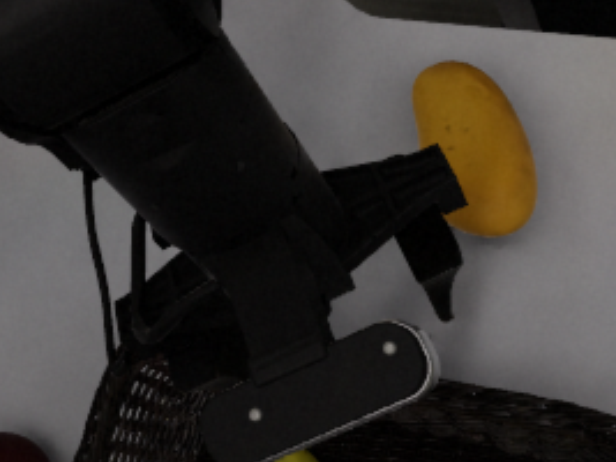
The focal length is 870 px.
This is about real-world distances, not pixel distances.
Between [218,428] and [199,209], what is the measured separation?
6.7 centimetres

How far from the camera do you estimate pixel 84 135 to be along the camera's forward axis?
236 millimetres

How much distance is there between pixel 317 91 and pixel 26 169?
0.820 feet

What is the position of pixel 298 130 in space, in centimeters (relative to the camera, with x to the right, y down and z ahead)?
(-0.7, -6.9, 59.1)

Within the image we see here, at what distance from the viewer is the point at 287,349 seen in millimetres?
265

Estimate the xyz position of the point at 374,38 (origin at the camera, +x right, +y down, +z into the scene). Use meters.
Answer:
(0.045, -0.131, 0.587)

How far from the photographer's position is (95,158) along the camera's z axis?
0.810ft

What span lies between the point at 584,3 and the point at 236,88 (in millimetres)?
728

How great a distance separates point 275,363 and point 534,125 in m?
0.316

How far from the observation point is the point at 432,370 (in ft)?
0.847

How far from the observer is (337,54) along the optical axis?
59.5 centimetres

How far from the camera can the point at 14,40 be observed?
206 millimetres

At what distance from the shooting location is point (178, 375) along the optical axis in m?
0.351

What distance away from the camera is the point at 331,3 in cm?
60.9

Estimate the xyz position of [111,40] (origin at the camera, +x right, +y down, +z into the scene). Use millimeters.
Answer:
(-48, -47, 210)

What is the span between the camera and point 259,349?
269mm
